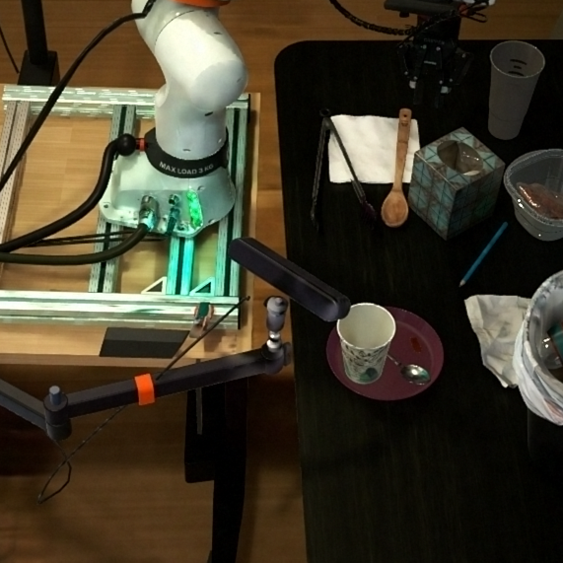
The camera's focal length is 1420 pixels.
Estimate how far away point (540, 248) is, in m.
2.465
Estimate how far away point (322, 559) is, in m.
2.037
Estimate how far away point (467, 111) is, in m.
2.686
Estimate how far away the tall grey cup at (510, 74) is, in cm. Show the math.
Actual size ≈ 18.0 cm
Edge pixels: (490, 132), (523, 42)
Apparent size = √((523 − 490)² + (132 − 42)²) = 96 px
Depth = focal length × actual size / apparent size = 1420 × 18.0 / 96 = 266.2 cm
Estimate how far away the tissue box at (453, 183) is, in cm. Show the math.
Actual size ≈ 17.0 cm
Edge pixels: (422, 217), (487, 147)
Apparent size = √((487 − 422)² + (217 − 147)²) = 96 px
Depth = focal length × actual size / apparent size = 1420 × 17.0 / 96 = 251.5 cm
